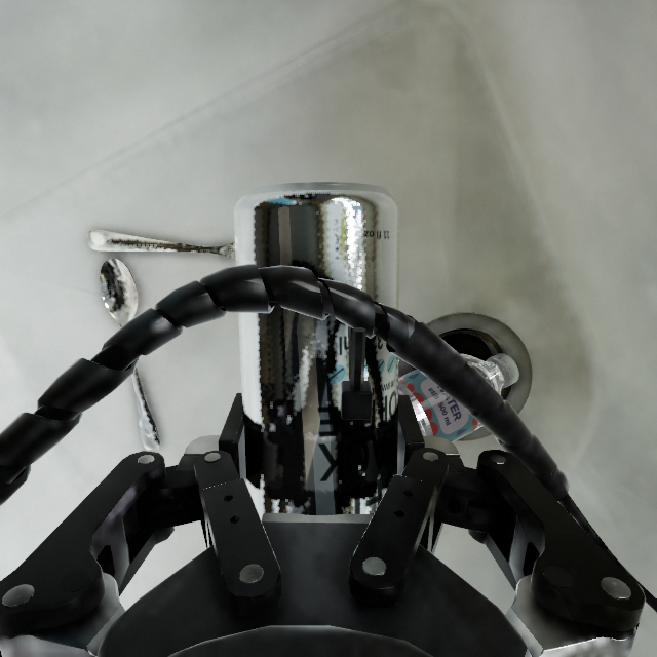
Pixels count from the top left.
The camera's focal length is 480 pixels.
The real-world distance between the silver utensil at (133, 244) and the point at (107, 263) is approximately 0.03 metres.
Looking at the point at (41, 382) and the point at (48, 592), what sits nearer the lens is the point at (48, 592).
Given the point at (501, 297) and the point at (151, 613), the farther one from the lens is the point at (501, 297).
